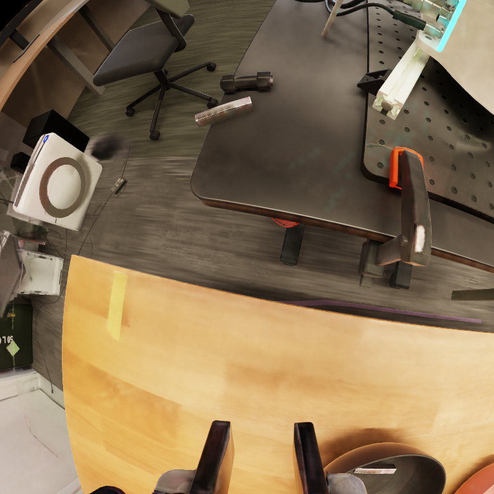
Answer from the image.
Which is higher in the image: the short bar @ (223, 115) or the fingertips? The short bar @ (223, 115)
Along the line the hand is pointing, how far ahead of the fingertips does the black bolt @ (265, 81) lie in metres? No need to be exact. 0.14 meters
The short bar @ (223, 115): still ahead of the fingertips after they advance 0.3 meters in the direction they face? No
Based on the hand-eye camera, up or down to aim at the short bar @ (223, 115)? Up
